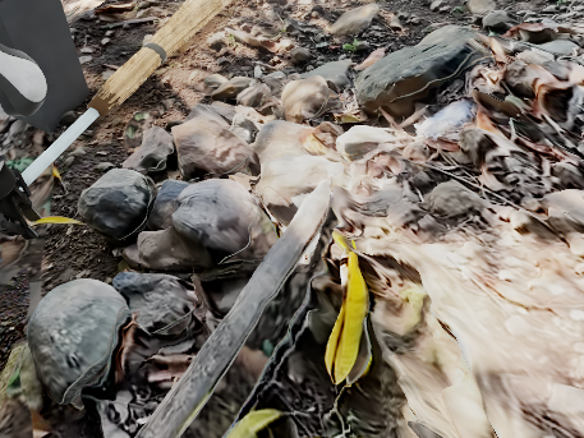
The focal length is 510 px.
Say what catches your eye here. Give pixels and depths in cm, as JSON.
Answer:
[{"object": "round grey rock", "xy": [68, 360], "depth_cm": 72.5}, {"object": "broom", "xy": [105, 100], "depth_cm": 117.4}]

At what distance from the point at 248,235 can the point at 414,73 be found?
43.2 centimetres

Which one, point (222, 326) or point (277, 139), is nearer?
point (222, 326)

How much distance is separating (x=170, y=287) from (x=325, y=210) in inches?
10.36

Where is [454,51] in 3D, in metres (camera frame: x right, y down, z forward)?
(0.307, -0.317, 0.941)

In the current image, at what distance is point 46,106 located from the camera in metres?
1.164

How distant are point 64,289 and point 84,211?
190 millimetres

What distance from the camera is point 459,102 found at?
35.60 inches

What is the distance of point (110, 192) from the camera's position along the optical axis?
0.934m

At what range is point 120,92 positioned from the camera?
46.95 inches

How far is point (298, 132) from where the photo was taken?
3.326 ft

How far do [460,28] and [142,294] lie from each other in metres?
0.850

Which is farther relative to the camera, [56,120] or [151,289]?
[56,120]

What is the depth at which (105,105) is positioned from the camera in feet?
3.846

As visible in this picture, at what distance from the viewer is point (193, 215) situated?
0.815m

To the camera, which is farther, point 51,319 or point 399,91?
point 399,91

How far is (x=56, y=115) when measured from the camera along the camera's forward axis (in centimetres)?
120.7

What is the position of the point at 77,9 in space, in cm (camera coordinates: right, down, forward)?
(-61.1, -59.9, 149.4)
